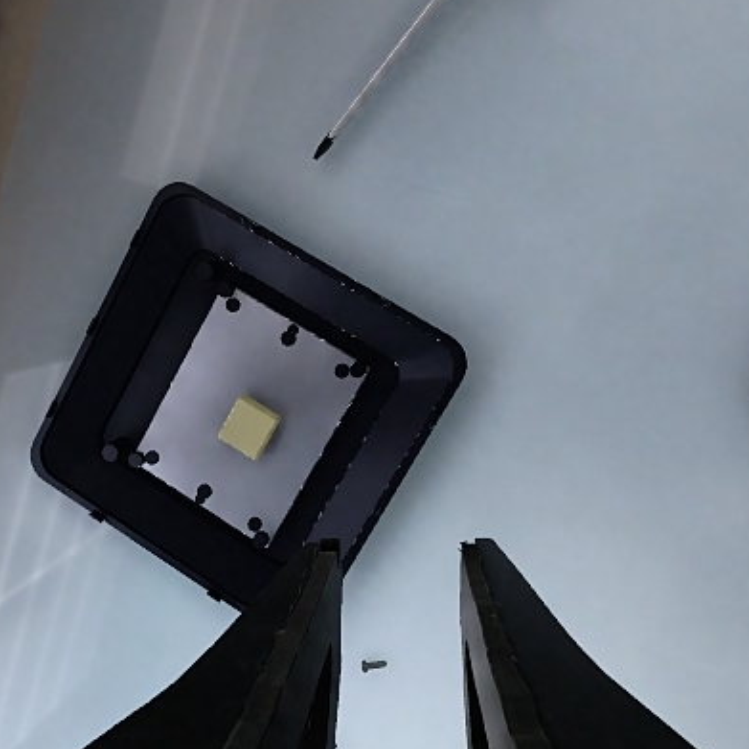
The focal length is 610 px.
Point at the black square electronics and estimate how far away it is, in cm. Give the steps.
Pixel: (167, 422)
Opposite edges: (88, 325), (390, 501)
Apparent size = sqrt((390 - 88)**2 + (501 - 325)**2) = 350 px
Actual size ~ 10.8 cm
Distance from the camera = focal length * actual size / apparent size = 610 * 10.8 / 350 = 18.8 cm
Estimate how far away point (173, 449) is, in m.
0.191
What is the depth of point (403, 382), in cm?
18.1
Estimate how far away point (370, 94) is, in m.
0.177
